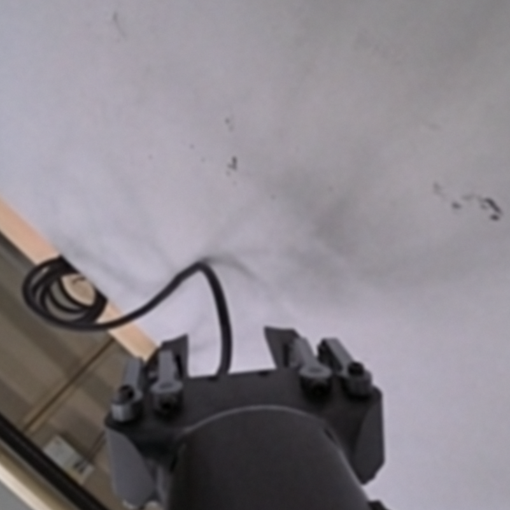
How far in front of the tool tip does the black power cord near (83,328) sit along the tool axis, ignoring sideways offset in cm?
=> 6.8
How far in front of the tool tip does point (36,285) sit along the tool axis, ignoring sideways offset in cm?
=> 12.4
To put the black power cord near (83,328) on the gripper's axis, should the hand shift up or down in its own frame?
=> down
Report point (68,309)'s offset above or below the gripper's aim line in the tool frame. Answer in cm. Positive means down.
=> 2.6
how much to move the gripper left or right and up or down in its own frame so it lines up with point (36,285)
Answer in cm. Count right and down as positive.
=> -18.0, -1.1
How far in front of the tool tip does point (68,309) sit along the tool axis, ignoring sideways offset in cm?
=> 18.0
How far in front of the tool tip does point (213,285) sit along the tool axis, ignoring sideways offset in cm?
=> 0.6
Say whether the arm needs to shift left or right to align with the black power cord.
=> left
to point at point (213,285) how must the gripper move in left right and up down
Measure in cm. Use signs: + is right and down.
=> -0.8, -3.0
